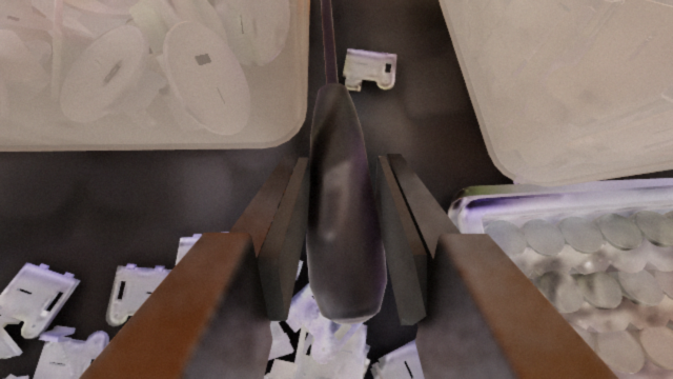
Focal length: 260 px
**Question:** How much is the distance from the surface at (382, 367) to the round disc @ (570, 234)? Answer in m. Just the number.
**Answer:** 0.069

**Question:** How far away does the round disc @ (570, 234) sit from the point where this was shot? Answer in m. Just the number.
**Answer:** 0.077

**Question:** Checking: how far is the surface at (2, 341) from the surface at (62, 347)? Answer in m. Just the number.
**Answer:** 0.016

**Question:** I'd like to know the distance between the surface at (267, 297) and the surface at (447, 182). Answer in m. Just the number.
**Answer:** 0.076

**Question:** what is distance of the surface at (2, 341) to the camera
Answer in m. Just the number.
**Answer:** 0.079

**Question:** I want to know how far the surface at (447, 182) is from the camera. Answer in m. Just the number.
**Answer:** 0.093

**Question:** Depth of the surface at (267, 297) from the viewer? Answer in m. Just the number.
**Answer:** 0.041

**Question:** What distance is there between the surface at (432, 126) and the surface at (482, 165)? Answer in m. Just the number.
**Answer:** 0.023

